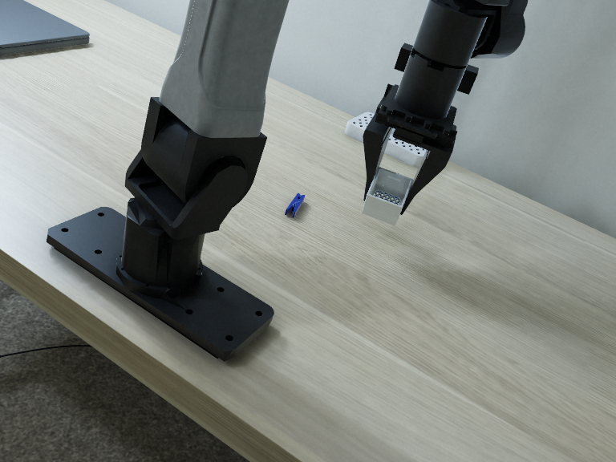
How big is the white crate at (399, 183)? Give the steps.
Actual size ≈ 5.4 cm
Opposite edges: (377, 219), (395, 172)
Size in pixels = √((395 - 377)² + (219 - 172)²) = 50 px
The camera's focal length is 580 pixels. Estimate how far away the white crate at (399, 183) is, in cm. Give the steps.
Depth = focal length × actual size / size in pixels = 580 × 5.4 / 50 = 62.6 cm
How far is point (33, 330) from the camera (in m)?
1.35
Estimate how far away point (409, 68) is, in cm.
57.5
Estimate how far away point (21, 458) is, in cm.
109.4
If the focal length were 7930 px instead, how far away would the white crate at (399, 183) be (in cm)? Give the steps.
Depth = focal length × actual size / size in pixels = 7930 × 5.4 / 50 = 856.4 cm
